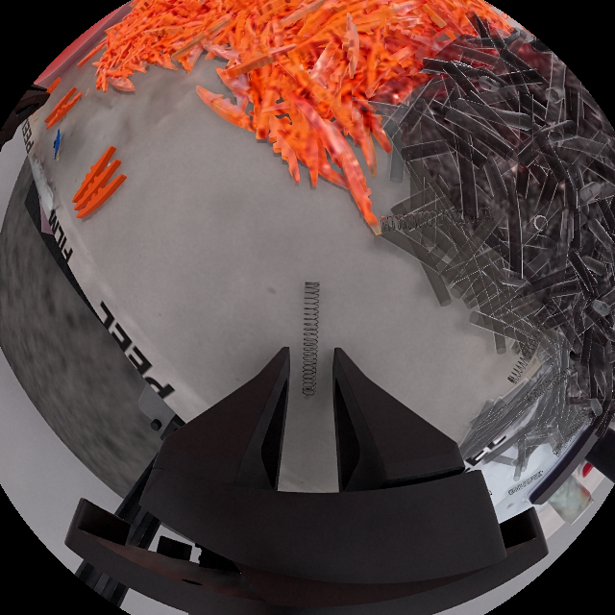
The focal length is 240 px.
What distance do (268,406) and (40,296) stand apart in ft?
5.91

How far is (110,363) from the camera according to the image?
90.4 cm

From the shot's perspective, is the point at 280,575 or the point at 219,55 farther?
the point at 219,55

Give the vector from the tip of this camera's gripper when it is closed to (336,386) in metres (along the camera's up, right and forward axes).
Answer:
(-0.011, 0.011, -0.013)

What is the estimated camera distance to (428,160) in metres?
0.09

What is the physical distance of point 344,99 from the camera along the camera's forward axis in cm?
8.8

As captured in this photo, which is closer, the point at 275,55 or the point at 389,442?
the point at 389,442

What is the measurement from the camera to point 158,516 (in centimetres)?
2.7

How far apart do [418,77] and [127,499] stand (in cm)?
77.1

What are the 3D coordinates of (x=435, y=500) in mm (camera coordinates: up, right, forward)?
(-36, 24, 31)

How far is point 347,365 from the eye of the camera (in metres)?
0.09

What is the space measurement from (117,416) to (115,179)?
4.711ft

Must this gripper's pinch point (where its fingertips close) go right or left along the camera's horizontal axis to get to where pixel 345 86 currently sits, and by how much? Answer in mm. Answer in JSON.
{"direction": "right", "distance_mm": 17}

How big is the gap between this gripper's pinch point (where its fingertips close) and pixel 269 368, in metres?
0.04

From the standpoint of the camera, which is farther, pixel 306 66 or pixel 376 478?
pixel 306 66

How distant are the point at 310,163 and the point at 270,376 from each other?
3.69 inches

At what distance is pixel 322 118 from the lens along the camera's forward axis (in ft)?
0.31

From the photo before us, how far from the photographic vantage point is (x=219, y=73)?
8.9cm

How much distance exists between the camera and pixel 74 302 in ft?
2.79

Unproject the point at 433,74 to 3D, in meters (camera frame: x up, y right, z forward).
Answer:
(0.131, 0.071, 0.079)

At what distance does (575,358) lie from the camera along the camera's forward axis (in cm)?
10.2

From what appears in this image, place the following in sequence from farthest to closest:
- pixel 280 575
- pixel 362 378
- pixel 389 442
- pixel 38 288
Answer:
pixel 38 288 > pixel 362 378 > pixel 389 442 > pixel 280 575

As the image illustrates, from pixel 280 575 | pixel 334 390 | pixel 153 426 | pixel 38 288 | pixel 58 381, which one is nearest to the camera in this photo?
pixel 280 575

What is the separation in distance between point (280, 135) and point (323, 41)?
2.69 inches

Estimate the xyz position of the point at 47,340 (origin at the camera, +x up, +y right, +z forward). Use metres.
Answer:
(-0.208, -1.633, 0.897)

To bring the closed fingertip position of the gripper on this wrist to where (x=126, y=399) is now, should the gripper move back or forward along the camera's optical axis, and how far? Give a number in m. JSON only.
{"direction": "forward", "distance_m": 0.822}

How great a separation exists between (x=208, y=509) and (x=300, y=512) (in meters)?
0.02
